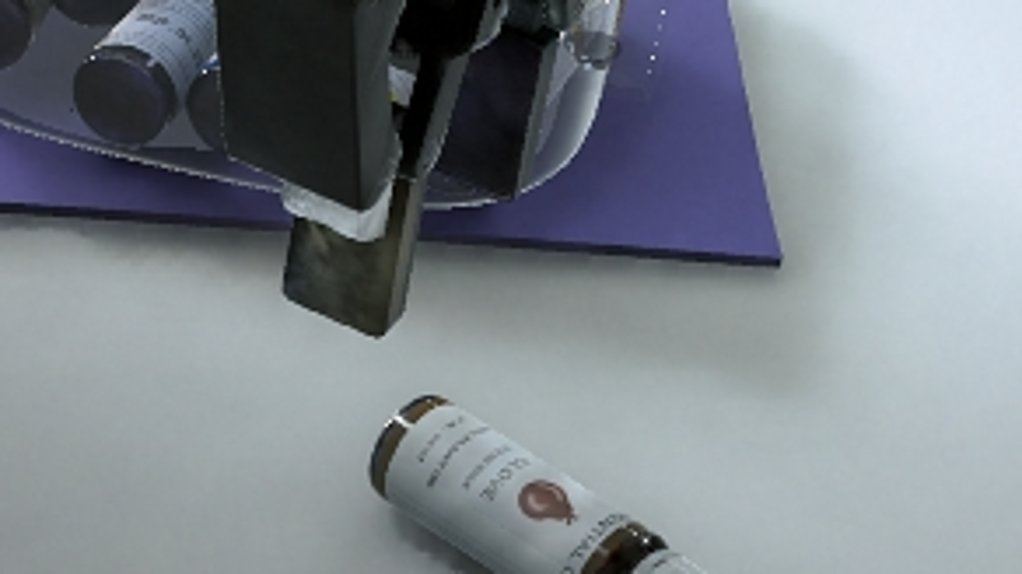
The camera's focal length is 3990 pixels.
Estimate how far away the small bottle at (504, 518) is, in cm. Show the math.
Real size ~ 2.3 cm
Edge pixels: (478, 559), (542, 461)
Apparent size = sqrt((542 - 478)**2 + (559 - 461)**2) = 117 px
Depth = focal length * real size / apparent size = 3990 * 2.3 / 117 = 78.4 cm
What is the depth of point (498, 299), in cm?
88.5
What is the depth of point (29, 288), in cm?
85.7
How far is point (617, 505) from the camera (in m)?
0.830
